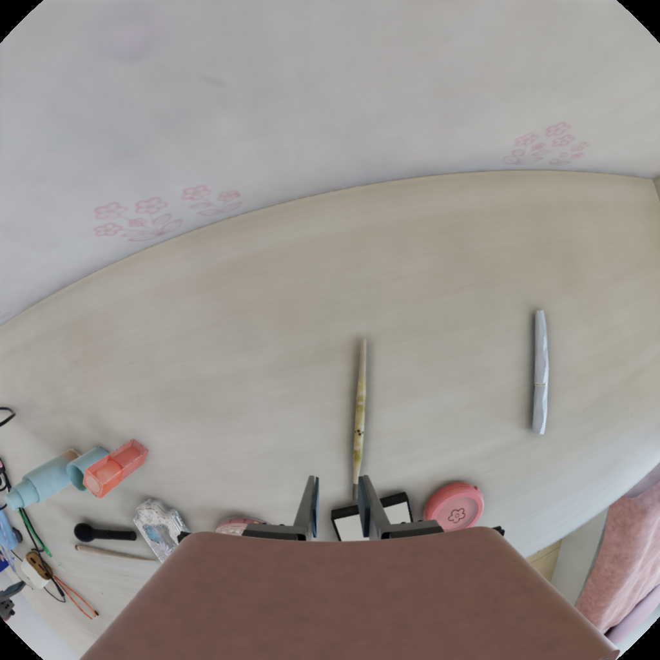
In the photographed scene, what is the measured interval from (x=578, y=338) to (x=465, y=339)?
14.2 centimetres

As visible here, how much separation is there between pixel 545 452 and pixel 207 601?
32.5 cm

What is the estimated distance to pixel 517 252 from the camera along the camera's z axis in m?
0.233

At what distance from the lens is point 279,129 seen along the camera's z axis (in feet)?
0.429

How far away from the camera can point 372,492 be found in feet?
0.517

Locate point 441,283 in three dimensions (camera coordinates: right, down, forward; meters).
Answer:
(0.091, -0.038, 0.234)

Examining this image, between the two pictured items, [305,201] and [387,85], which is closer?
[387,85]

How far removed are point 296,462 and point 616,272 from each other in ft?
1.330

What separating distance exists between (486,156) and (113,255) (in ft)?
1.099

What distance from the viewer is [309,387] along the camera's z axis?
0.778 feet

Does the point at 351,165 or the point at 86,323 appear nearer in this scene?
the point at 351,165

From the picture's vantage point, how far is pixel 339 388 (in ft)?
0.779

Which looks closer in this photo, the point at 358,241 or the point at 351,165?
the point at 351,165

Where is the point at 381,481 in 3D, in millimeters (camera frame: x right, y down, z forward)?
(45, 134, 241)

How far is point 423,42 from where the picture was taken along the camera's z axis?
0.078 meters

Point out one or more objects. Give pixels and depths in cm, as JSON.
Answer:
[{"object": "black makeup brush", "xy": [80, 533], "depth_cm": 22.0}, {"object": "light blue foundation bottle", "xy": [43, 483], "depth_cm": 17.1}, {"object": "yellow thin brush", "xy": [363, 354], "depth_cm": 23.0}, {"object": "translucent red cosmetic tube", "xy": [128, 459], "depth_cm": 20.9}, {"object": "pale faceted tube", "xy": [540, 379], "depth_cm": 22.6}]

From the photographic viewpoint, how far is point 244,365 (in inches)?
9.31

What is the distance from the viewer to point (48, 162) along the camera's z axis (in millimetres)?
78
